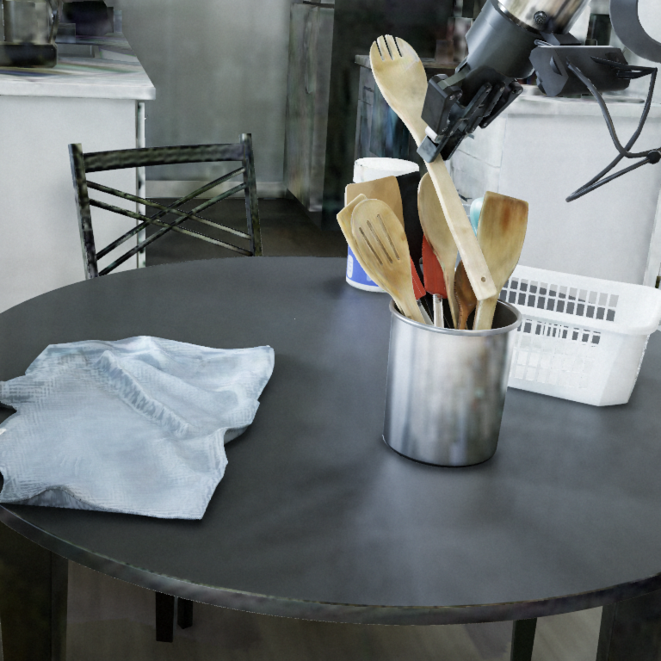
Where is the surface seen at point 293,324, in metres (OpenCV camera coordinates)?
(-0.055, -0.008, 1.427)

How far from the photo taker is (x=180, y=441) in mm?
1021

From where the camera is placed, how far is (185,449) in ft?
3.31

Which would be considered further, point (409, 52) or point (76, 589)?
point (76, 589)

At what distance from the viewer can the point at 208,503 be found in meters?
0.92

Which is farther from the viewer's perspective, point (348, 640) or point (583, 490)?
point (348, 640)

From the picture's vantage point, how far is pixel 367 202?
0.99 metres

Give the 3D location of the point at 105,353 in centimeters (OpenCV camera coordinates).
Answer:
(-28.7, 2.9, 122.3)

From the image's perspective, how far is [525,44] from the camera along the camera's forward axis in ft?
2.91

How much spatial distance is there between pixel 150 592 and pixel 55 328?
2.876ft

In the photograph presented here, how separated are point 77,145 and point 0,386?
0.99m

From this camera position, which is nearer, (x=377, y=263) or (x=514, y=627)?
(x=377, y=263)

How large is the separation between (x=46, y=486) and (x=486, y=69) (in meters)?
0.58

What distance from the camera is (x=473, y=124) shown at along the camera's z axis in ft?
3.23

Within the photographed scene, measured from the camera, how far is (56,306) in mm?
1438

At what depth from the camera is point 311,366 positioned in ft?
4.20

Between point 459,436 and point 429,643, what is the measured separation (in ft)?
3.44
